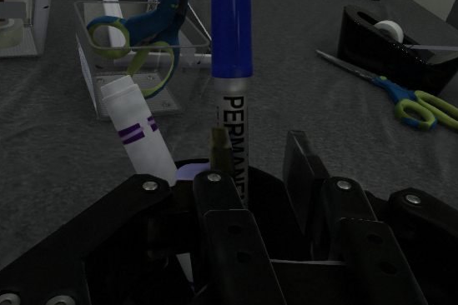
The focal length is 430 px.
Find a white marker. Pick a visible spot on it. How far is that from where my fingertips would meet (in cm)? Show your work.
Where the fingertips would meet: pixel (256, 151), depth ≈ 17.2 cm
White marker: pixel (137, 136), depth ≈ 15.7 cm
Ahead = object depth - fingertip depth = 15.7 - 17.2 = -1.5 cm
Right of the fingertips ≈ -4.5 cm
Down from the fingertips ≈ -0.8 cm
Total distance = √(ahead² + right² + down²) = √((-1.5)² + (-4.5)² + (-0.8)²) = 4.8 cm
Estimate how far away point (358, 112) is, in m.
0.46
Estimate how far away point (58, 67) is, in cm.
43.8
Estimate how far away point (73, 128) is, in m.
0.36
